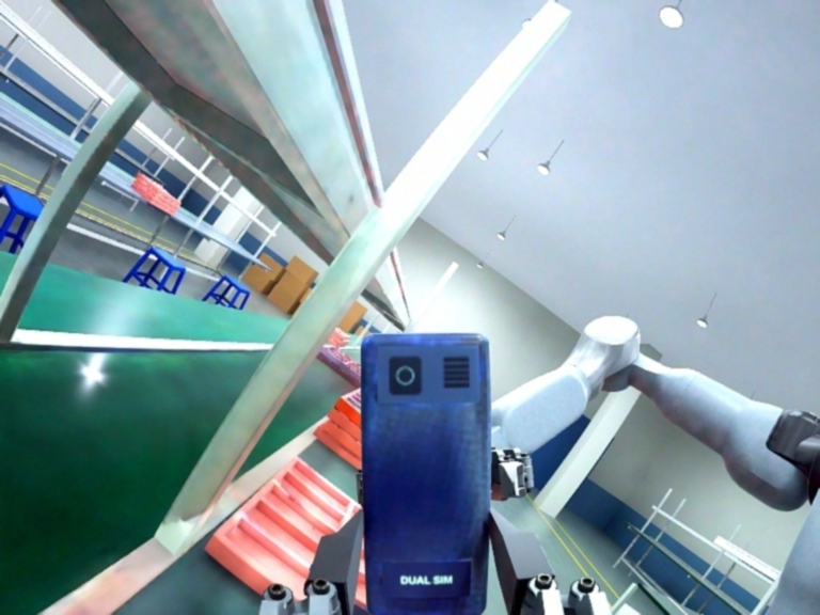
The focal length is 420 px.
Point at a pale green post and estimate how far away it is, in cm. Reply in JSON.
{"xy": [313, 311], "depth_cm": 40.8}
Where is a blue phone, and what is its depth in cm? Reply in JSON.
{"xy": [452, 501], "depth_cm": 16.2}
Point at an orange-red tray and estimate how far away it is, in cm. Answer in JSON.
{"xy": [340, 432], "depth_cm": 110.3}
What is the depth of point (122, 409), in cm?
57.4
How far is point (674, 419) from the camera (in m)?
0.512
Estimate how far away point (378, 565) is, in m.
0.159
